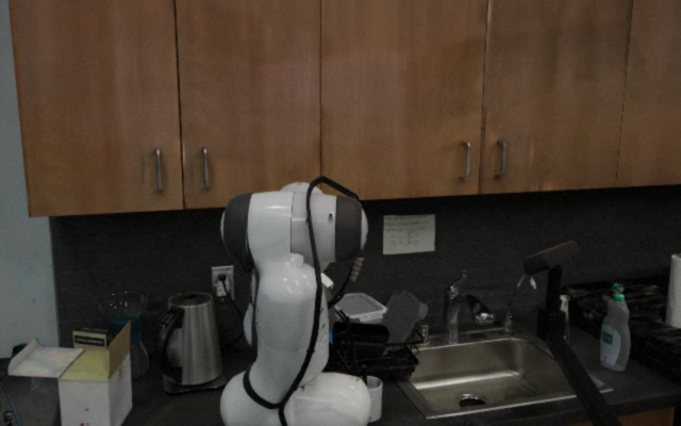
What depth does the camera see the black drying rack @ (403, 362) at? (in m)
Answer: 1.82 metres
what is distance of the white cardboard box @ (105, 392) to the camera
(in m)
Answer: 1.44 metres
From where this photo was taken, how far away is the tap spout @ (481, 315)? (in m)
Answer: 1.75 metres
